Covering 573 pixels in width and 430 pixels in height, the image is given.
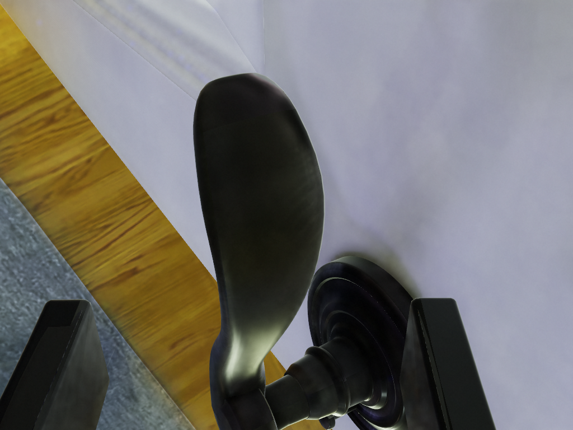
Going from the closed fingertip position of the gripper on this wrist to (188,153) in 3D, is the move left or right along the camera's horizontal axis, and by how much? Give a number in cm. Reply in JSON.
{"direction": "left", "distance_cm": 4.2}

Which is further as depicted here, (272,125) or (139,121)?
(139,121)

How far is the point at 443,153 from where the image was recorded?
0.132 meters

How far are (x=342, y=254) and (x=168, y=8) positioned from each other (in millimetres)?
161

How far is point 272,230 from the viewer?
0.343 ft

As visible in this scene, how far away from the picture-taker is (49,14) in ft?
1.635

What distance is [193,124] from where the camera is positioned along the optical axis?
0.332ft

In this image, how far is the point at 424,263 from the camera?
0.150 m

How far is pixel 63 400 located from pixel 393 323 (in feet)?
0.316

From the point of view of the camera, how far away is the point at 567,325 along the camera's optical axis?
116 millimetres

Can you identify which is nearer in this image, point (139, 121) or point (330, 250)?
point (330, 250)

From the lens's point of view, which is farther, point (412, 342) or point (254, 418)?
point (254, 418)

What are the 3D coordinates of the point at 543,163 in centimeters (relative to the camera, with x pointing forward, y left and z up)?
(11.0, -4.9, 1.0)

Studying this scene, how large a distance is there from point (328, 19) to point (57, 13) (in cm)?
38.3

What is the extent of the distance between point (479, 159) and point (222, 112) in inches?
2.27

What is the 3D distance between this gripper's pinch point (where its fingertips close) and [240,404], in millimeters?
51

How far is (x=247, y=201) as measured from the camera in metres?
0.100

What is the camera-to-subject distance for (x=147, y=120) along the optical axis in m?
0.332

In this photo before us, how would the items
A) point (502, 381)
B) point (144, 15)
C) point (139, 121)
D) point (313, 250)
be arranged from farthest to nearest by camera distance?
point (139, 121), point (144, 15), point (502, 381), point (313, 250)

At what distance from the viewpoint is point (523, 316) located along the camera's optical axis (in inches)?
4.94

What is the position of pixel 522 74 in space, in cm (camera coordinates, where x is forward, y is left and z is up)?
(10.8, -4.4, 2.6)

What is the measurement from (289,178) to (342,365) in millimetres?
83

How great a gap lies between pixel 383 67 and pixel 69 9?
1.176 feet

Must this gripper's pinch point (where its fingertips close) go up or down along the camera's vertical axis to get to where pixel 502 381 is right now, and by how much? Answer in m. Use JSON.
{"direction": "down", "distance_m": 0.019}

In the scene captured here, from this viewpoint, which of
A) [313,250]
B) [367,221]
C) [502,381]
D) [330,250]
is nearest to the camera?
[313,250]

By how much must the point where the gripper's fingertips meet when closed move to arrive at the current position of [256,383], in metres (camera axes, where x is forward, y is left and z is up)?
(0.045, 0.002, -0.025)

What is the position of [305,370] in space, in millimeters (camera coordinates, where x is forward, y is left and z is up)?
(166, -6, -45)
